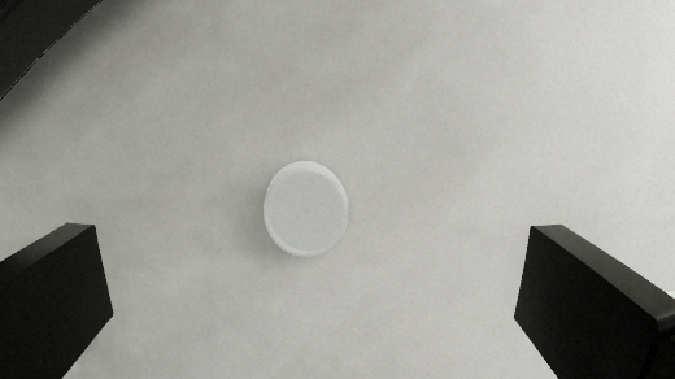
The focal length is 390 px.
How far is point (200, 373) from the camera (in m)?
0.133
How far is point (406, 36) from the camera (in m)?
0.118
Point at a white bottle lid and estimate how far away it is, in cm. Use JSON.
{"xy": [310, 212], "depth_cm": 11.6}
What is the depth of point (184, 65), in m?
0.119
